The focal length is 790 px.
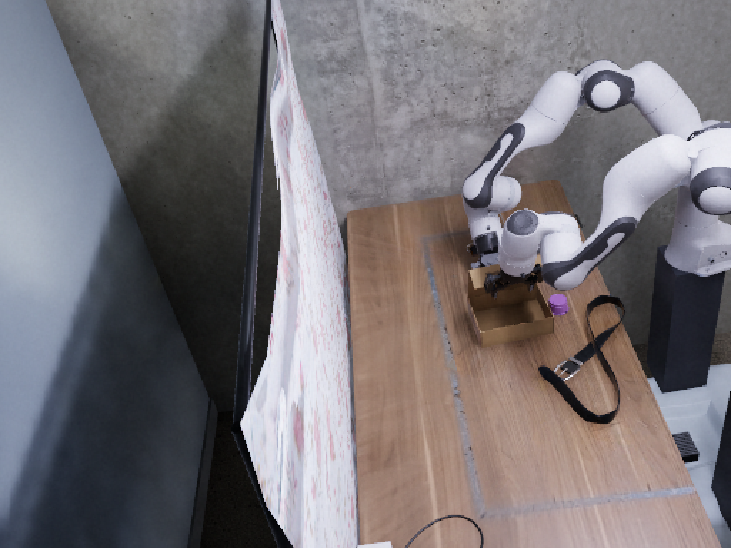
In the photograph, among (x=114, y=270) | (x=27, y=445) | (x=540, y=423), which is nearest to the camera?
(x=27, y=445)

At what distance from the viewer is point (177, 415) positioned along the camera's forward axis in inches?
108.85

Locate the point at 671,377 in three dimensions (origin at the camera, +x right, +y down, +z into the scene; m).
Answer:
(0.958, 0.324, 2.466)

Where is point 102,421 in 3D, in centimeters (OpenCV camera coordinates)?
(-71.3, 40.0, 213.4)

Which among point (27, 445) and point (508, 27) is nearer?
point (27, 445)

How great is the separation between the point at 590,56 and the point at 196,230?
4.552 ft

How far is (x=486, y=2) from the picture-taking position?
2.280 m

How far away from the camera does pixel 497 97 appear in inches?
97.28

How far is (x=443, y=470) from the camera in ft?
5.970

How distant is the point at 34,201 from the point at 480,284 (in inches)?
44.45

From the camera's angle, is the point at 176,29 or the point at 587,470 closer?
the point at 587,470

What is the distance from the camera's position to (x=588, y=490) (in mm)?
1721

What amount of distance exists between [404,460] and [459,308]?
53.7 cm

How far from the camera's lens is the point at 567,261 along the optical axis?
5.665 feet

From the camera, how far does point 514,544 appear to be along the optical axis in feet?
5.407

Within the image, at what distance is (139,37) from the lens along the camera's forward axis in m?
2.249

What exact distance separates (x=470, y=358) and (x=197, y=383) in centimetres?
136.4
